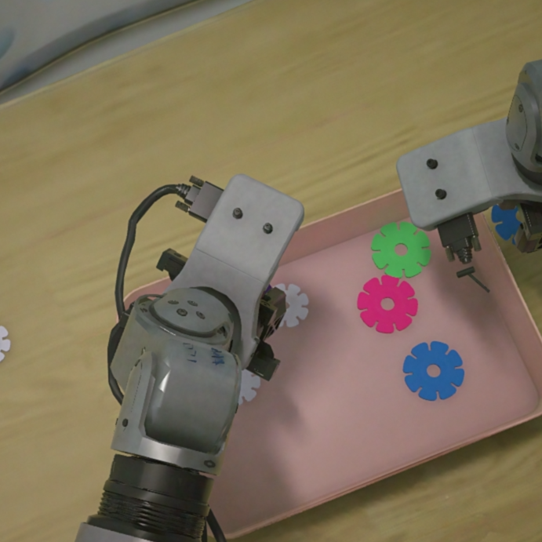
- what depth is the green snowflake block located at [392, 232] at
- about 1181mm
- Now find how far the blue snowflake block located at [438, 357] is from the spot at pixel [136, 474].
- about 341mm
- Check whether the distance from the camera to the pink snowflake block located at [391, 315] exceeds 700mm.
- yes
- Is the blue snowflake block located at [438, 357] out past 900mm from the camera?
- yes
